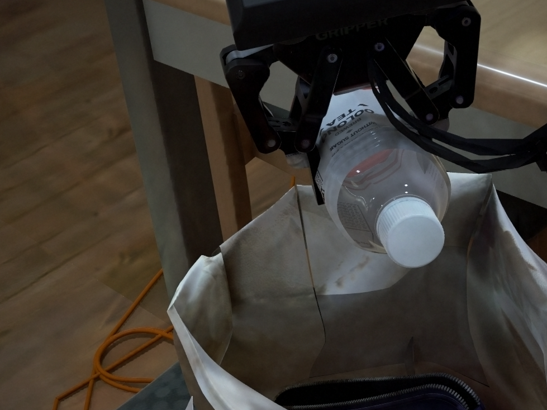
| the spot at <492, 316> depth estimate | 0.885 m |
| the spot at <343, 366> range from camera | 0.998 m |
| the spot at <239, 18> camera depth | 0.590 m |
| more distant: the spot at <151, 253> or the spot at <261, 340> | The spot at <151, 253> |
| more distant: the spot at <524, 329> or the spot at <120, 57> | The spot at <120, 57> |
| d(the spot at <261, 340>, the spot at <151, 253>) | 1.216 m |
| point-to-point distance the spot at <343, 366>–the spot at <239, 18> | 0.462 m |
